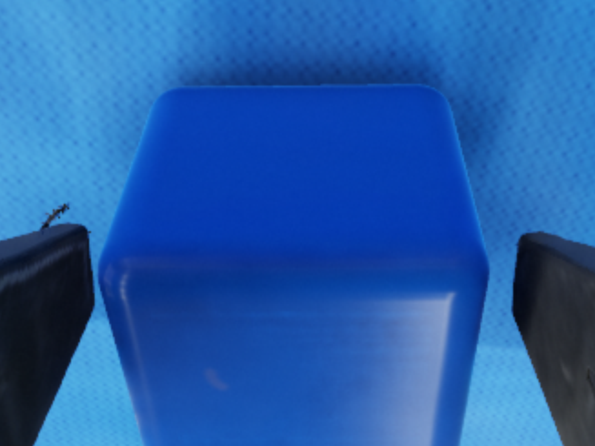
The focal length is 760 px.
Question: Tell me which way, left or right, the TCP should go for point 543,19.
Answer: Should be right.

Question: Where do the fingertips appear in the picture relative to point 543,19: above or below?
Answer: The fingertips appear below point 543,19 in the picture.

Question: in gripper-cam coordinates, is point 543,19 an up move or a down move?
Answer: It has to go up to point at point 543,19.

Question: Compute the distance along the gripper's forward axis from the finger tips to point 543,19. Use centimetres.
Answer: Close to 1.1 centimetres.

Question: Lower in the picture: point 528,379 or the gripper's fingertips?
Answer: In the picture, point 528,379 appears lower than the gripper's fingertips.

